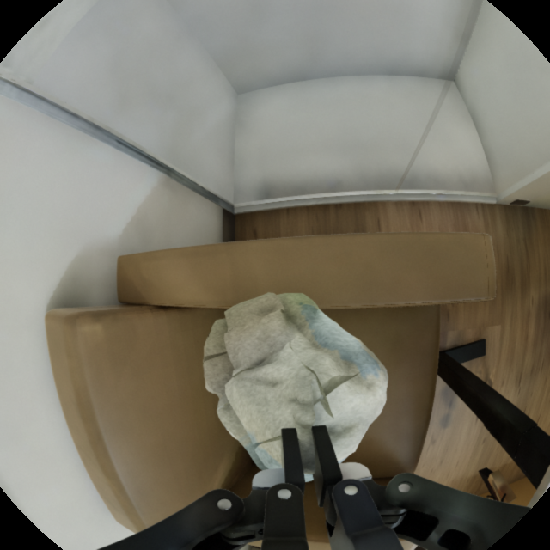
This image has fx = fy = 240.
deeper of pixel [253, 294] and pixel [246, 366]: pixel [253, 294]
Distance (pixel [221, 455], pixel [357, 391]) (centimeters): 53.9
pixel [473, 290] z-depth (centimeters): 25.2
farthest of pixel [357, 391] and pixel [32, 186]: pixel [32, 186]
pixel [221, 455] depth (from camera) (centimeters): 45.8
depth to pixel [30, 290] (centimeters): 26.5
